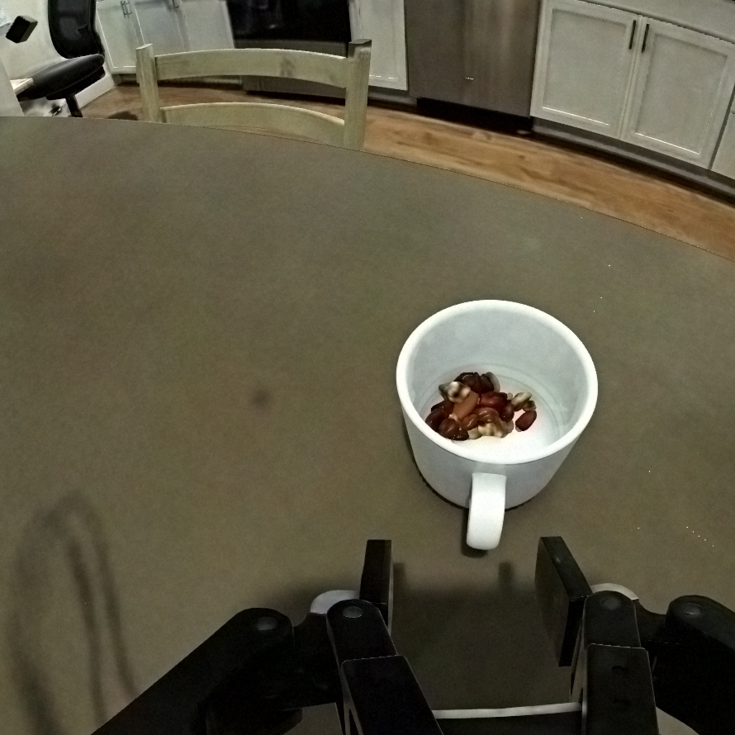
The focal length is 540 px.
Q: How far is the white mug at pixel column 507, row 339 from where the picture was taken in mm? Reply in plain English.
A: The camera sees the white mug at pixel column 507, row 339 at a depth of 271 millimetres.
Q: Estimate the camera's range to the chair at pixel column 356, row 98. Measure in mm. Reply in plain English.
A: From the viewpoint of this photo, the chair at pixel column 356, row 98 is 640 millimetres away.
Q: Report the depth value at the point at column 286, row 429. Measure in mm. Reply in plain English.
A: The depth of the point at column 286, row 429 is 311 millimetres.
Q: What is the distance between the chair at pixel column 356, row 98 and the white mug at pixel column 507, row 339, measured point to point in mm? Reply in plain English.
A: The segment joining the chair at pixel column 356, row 98 and the white mug at pixel column 507, row 339 has a length of 506 millimetres.
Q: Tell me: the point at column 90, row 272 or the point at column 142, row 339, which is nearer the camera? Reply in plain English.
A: Of the point at column 90, row 272 and the point at column 142, row 339, the one in front from the camera's view is the point at column 142, row 339.
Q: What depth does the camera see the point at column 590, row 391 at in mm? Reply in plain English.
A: Seen from the camera, the point at column 590, row 391 lies at a depth of 220 millimetres.
